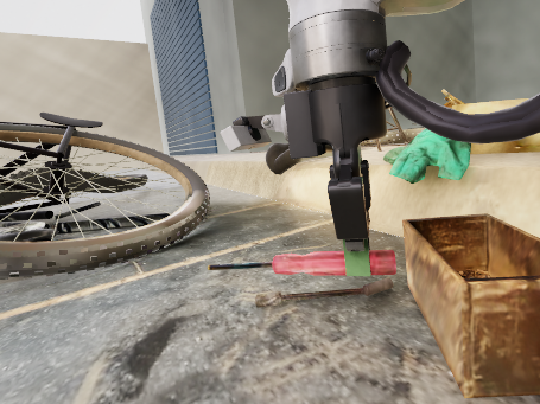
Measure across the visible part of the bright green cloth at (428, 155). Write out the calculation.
True size ≈ 17.6 cm
Opposite edges: (383, 159), (471, 152)
Apparent size = sqrt((471 - 383)^2 + (159 - 152)^2) = 88 px
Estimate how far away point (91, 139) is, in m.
1.057
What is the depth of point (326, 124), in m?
0.265
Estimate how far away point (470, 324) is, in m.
0.227
